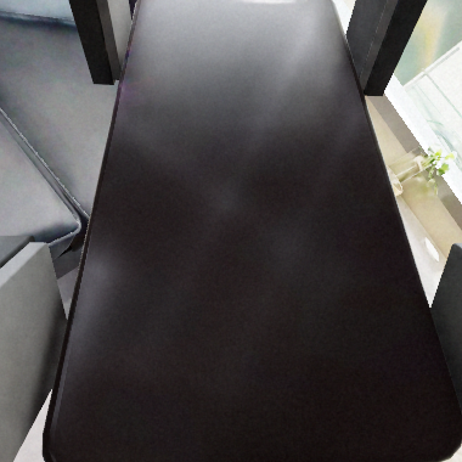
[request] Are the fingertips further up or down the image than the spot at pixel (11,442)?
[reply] In the image, the fingertips appear further up.
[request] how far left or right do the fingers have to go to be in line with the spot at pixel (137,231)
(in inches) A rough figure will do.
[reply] 1 inch to the left.
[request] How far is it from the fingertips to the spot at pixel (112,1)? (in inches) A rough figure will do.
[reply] 4 inches.
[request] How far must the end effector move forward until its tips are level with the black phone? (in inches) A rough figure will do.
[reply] 1 inch.
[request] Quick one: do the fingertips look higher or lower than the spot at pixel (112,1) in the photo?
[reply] The fingertips are lower in the photo.
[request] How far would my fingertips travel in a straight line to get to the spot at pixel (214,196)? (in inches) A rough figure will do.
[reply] 1 inch.
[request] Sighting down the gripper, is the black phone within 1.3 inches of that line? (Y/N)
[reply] Y.
